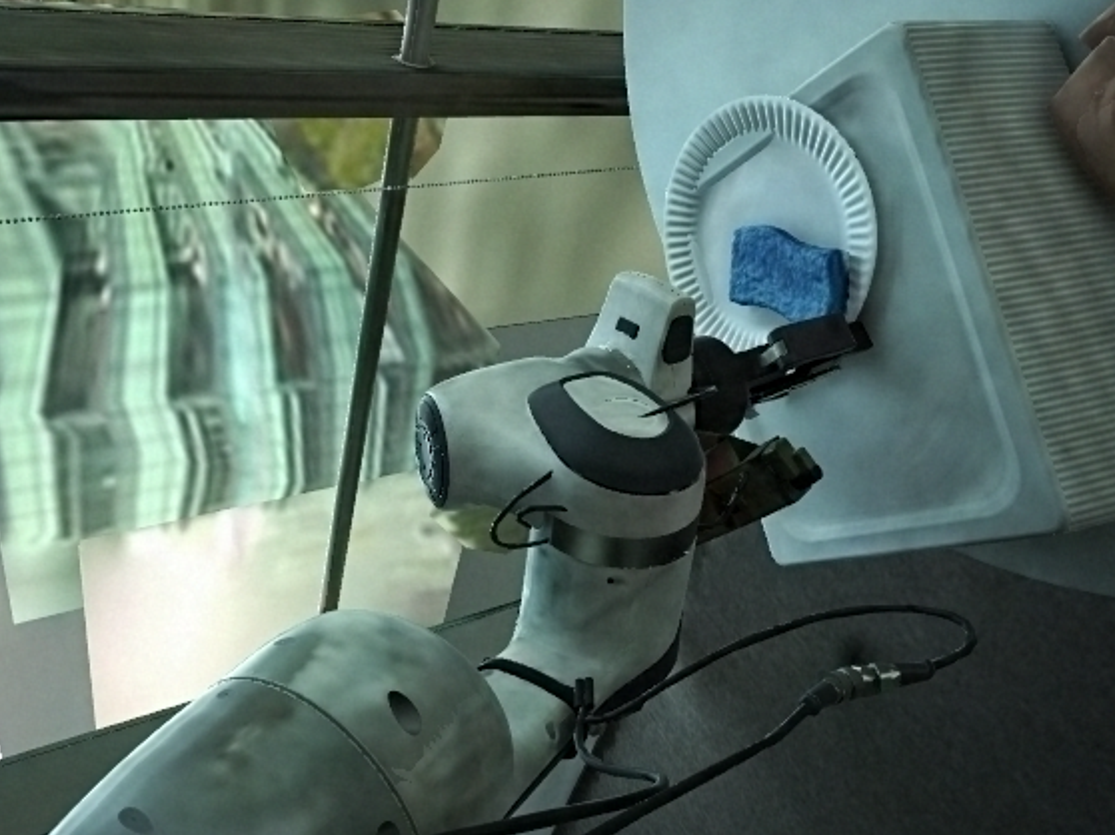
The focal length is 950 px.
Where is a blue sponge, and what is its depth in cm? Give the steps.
Location: (784, 286)
Edge pixels: (777, 312), (800, 241)
Size in pixels = √((800 − 777)² + (312 − 241)²) = 75 px
Real size ≈ 5.8 cm
Depth = focal length × real size ÷ size in pixels = 950 × 5.8 ÷ 75 = 73.5 cm
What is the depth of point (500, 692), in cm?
49.0
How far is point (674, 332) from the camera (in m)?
0.598
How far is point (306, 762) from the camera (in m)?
0.295
